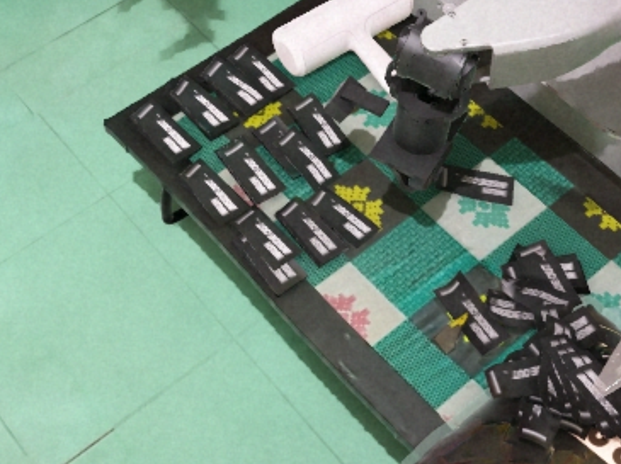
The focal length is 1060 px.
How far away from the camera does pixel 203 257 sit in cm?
150.9

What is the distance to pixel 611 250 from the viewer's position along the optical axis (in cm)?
124.9

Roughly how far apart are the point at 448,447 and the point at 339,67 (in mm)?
525

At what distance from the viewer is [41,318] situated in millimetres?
1448

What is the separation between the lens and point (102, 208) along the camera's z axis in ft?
5.07

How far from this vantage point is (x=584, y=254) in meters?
1.25

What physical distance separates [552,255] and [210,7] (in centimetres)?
80.2

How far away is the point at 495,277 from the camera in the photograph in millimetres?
1223

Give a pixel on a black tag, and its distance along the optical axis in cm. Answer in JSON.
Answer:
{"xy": [540, 427], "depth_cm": 108.0}

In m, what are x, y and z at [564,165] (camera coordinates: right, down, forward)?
(0.308, -0.081, 1.309)

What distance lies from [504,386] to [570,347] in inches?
3.36

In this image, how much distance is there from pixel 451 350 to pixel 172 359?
0.42 meters

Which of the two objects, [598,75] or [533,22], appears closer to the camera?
[533,22]

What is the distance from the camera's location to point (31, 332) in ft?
4.71

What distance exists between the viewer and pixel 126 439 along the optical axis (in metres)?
1.36

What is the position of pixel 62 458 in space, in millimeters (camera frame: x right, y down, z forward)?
(-315, 286, 1349)

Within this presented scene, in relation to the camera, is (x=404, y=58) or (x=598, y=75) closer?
(x=404, y=58)
